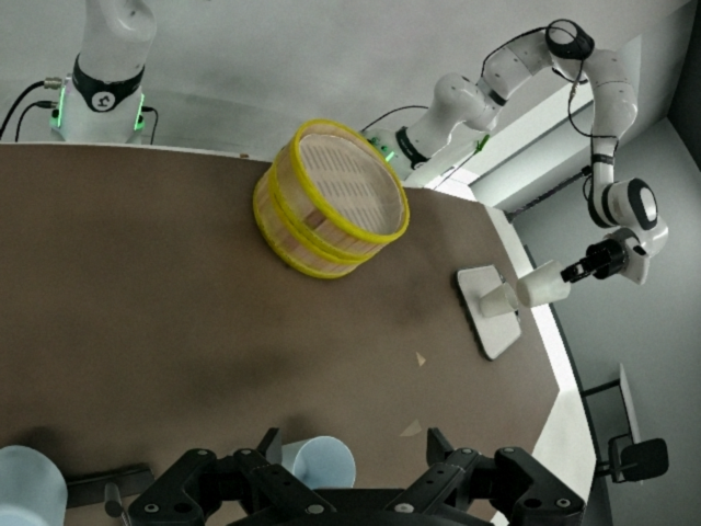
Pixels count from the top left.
<question>Looking down from my wrist, is the bamboo steamer tier at pixel (277, 238) off to my left?
[A] No [B] Yes</question>
<answer>[B] Yes</answer>
<question>State whether the surface at (220, 514) appears left or right of the gripper.
[A] left [B] right</question>
<answer>[A] left</answer>
<question>what's the in-plane offset to the surface at (8, 365) from the tool tip's line
[A] left by 0.33 metres; up by 0.00 metres [B] right by 0.33 metres; up by 0.00 metres</question>
<answer>[A] left by 0.33 metres; up by 0.00 metres</answer>
<question>Please tell me if, in the camera image, the end effector must shift up or down to be aimed at the surface at (220, 514).
[A] down [B] up</question>
<answer>[A] down</answer>
<question>From the tips of the fingers, how far is it to the bamboo steamer at pixel (286, 182)?
[A] 0.34 metres [B] 0.56 metres</question>
<answer>[A] 0.34 metres</answer>
<question>Operator question: is the surface at (205, 260) on the right of the gripper?
[A] No [B] Yes</question>
<answer>[A] No</answer>
<question>To aim at the bamboo steamer tier at pixel (277, 238), must I shift up or down in what my camera sees?
[A] down [B] up</question>
<answer>[B] up</answer>
